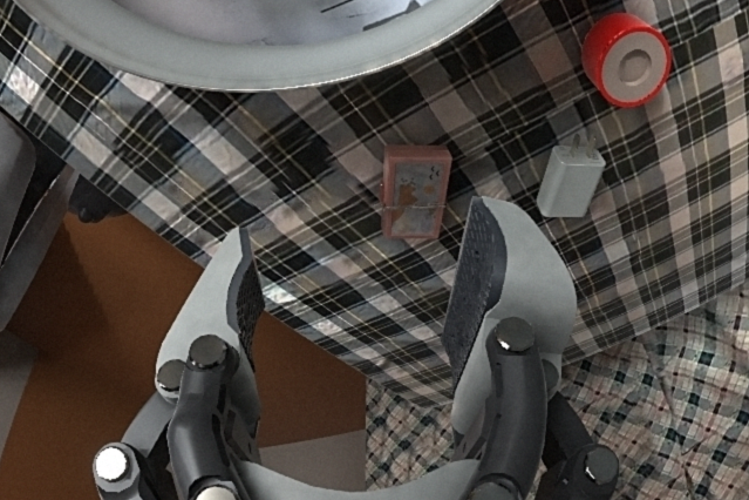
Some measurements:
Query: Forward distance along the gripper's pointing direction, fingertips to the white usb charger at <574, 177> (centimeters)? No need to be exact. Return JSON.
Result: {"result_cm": 12}
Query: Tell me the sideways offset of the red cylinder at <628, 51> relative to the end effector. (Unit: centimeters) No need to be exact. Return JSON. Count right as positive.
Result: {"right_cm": 15}
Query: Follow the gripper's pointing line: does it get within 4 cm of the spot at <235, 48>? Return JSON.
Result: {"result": false}
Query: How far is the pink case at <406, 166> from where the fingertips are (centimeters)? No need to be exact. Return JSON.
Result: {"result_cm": 15}
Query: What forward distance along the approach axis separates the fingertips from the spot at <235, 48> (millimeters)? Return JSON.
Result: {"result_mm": 128}
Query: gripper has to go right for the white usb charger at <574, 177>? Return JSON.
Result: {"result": true}
